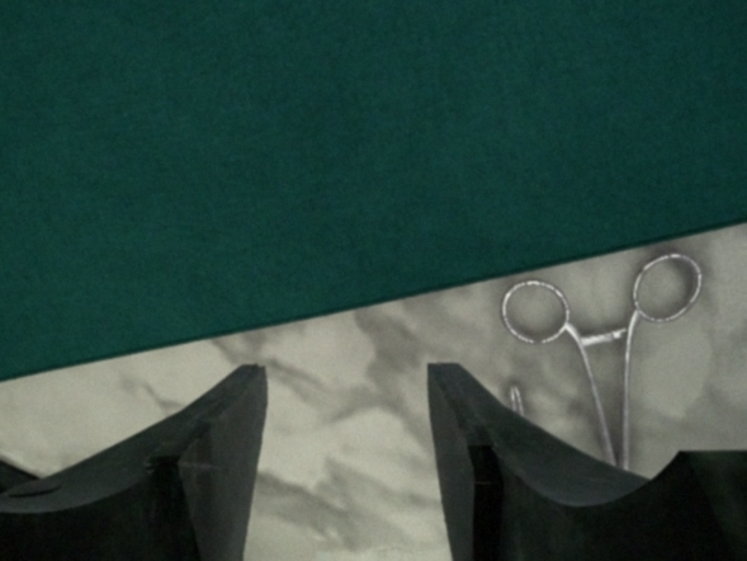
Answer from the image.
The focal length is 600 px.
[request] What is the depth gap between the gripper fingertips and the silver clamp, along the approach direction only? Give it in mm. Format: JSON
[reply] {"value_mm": 47}
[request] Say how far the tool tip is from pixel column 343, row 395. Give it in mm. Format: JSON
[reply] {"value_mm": 91}
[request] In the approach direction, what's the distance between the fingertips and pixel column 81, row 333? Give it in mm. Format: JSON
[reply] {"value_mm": 54}
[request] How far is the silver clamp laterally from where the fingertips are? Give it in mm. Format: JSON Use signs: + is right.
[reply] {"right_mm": 76}
